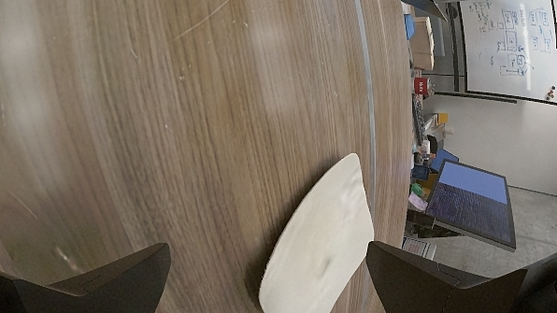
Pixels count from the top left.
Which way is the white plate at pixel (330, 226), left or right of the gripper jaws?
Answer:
right
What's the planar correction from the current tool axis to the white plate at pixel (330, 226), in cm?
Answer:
8.6 right / 7.7 down
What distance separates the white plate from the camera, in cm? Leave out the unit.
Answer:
31.7
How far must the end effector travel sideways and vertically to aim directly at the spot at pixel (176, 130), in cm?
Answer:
5.9 left / 4.9 up
